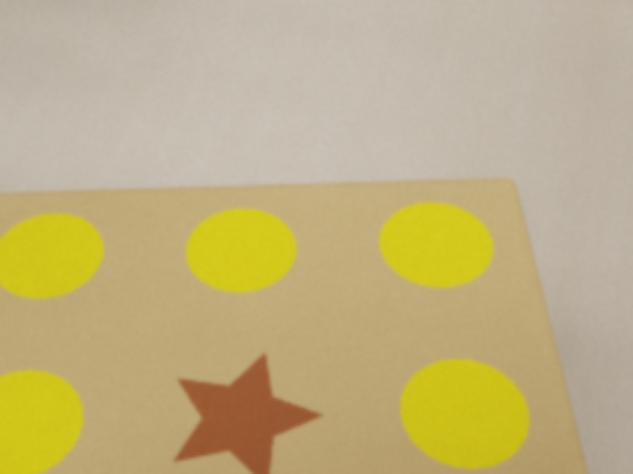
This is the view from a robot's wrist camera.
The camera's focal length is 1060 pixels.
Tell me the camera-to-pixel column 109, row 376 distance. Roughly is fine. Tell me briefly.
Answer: Depth: 9 centimetres.
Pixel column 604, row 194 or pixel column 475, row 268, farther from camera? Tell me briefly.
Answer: The more distant is pixel column 604, row 194.
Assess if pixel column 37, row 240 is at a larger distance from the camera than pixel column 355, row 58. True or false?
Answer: false
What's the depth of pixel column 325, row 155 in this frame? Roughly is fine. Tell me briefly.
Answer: It's 19 centimetres away.
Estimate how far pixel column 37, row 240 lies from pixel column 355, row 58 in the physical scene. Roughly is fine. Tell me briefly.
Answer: I get 12 centimetres.
